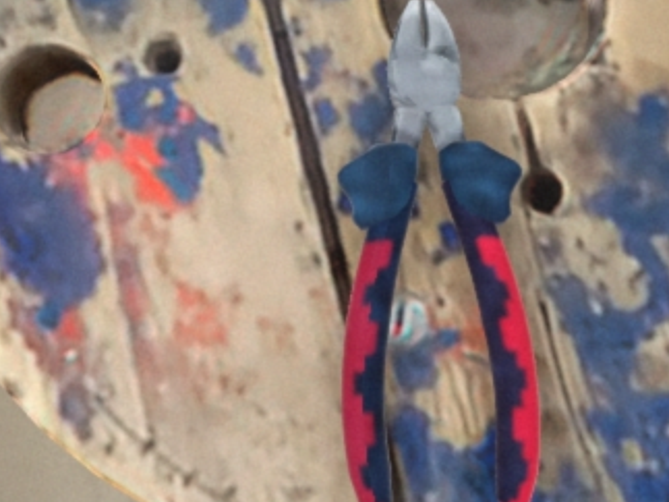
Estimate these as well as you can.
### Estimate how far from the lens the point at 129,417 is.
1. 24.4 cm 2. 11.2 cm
1. 24.4 cm

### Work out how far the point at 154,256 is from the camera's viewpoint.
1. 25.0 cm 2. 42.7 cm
1. 25.0 cm

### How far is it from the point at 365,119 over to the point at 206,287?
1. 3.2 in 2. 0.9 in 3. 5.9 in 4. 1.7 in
1. 3.2 in

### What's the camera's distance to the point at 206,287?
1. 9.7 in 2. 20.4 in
1. 9.7 in

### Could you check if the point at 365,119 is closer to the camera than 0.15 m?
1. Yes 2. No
2. No

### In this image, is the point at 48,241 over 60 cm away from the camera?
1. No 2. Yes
1. No

